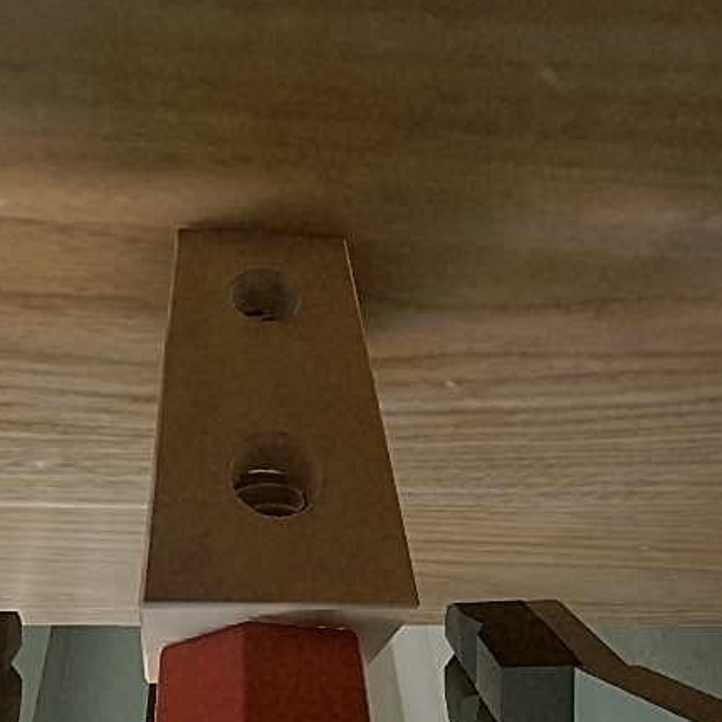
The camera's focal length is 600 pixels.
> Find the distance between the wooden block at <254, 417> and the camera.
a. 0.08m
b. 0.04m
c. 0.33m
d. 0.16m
a. 0.08m
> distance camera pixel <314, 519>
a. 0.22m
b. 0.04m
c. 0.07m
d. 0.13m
c. 0.07m
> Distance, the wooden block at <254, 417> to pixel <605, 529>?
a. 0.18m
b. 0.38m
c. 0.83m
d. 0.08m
a. 0.18m
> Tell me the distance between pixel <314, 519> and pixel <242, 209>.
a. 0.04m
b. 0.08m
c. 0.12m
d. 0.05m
d. 0.05m
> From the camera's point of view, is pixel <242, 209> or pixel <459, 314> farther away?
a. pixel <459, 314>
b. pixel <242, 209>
a. pixel <459, 314>
